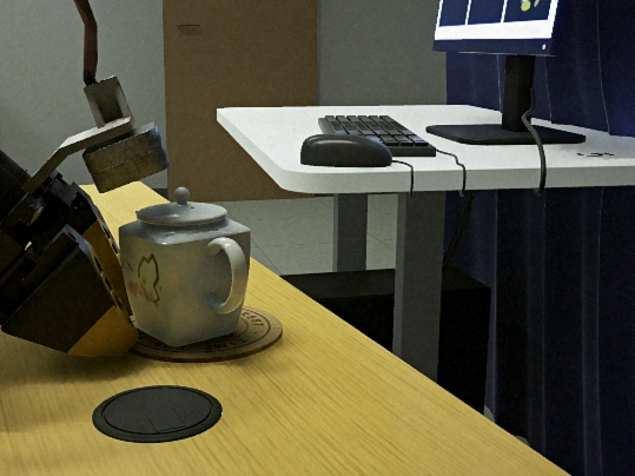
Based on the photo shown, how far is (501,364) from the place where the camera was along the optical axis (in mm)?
1975

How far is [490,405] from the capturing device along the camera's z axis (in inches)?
84.73

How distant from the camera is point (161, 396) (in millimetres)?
405

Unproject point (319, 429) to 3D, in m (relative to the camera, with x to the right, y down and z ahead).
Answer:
(0.001, 0.087, 0.379)

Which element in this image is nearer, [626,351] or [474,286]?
[626,351]

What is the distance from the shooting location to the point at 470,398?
1816mm

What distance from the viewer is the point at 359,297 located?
1696mm

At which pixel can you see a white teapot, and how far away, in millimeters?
[180,279], 449 millimeters

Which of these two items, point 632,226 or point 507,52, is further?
point 632,226

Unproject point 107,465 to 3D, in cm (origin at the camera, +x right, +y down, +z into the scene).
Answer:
(-8.7, 9.5, 34.2)

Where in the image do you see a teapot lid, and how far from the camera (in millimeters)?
(185, 216), 455 millimeters

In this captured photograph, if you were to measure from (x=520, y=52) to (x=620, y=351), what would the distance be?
0.610 meters

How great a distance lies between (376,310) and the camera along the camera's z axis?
1.709 metres

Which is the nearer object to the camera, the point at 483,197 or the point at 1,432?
the point at 1,432

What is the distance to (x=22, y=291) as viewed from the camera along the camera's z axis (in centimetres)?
43.2

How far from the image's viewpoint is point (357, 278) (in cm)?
182.3

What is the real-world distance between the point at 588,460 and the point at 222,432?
4.810 feet

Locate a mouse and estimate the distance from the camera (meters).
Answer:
[362, 145], 1.006 meters

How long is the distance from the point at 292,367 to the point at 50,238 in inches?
6.82

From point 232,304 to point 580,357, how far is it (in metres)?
1.373
